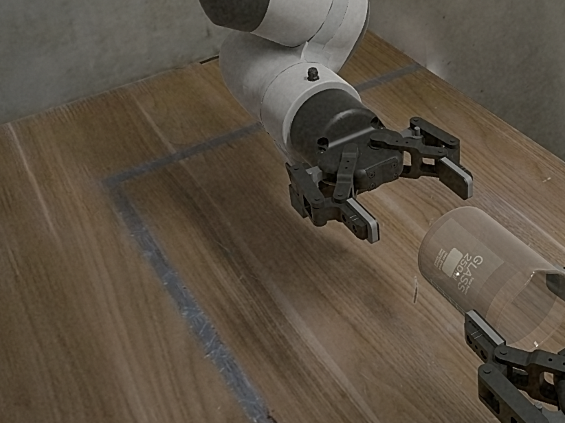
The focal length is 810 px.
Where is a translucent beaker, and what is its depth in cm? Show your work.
Location: (522, 299)
Endpoints: (428, 230), (558, 327)
Apparent size = sqrt((558 - 428)^2 + (327 - 230)^2) = 162 px
True size ≈ 11.6 cm
Depth = focal length * true size / apparent size = 810 * 11.6 / 162 = 58.0 cm
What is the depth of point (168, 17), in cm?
122.1
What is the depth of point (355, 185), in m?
0.691
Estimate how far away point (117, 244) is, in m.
0.917
